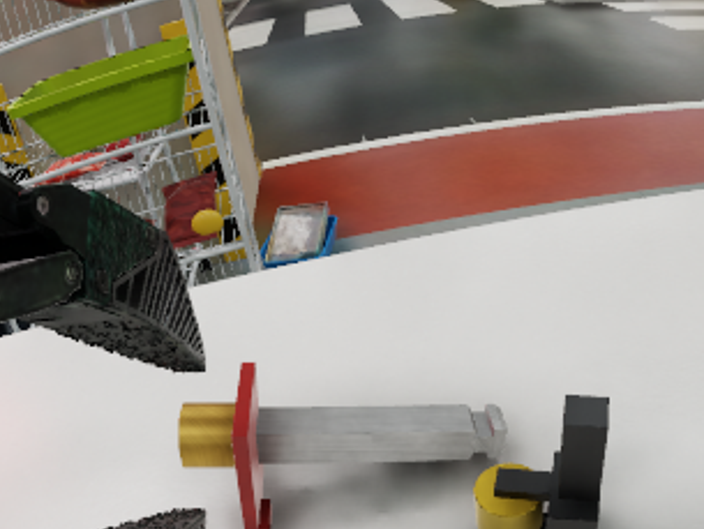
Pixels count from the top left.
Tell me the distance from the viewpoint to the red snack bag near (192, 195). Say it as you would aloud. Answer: one thousand three hundred eighty millimetres
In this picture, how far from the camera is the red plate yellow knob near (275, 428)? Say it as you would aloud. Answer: two hundred ten millimetres
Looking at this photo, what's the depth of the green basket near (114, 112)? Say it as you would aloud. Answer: one thousand two hundred millimetres
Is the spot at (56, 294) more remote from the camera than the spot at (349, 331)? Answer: no
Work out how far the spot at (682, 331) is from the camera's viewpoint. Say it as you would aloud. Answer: two hundred sixty-one millimetres
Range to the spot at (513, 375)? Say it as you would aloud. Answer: two hundred fifty-six millimetres
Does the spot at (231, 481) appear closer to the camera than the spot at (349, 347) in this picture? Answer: yes
